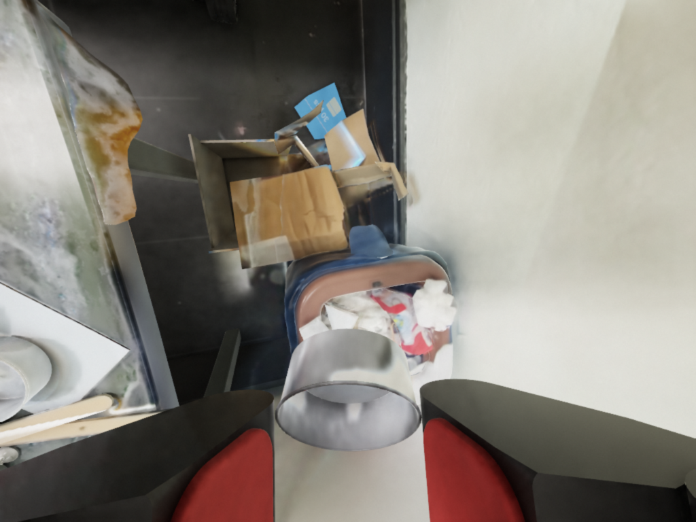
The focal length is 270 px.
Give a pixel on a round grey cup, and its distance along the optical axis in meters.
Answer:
[350,350], 0.073 meters

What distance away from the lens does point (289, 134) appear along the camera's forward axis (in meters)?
0.451

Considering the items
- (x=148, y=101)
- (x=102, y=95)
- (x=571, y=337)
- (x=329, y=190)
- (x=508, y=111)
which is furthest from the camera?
(x=148, y=101)

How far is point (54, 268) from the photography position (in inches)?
5.68

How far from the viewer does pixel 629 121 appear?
203 mm

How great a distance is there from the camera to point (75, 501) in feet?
0.130

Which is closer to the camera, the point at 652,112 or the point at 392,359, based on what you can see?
the point at 392,359

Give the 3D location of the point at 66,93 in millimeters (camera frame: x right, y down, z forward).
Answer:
(-142, -85, 134)

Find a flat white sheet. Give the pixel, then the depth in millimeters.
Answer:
(75,361), 157 millimeters

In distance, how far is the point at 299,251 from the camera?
16.76 inches

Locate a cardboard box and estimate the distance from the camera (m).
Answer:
(257,212), 0.404 m

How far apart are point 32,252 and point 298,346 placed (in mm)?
164

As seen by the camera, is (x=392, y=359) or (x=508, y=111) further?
(x=508, y=111)

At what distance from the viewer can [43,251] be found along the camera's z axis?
5.56 inches

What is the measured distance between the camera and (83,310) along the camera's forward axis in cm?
15.3

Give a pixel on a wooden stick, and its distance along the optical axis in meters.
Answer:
[61,412], 0.158 meters

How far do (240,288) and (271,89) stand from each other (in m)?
0.477

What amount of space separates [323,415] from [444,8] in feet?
1.717

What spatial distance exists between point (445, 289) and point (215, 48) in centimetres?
66.1

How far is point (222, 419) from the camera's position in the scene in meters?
0.066

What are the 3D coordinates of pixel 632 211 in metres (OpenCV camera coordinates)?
(0.222, -0.039, 0.208)
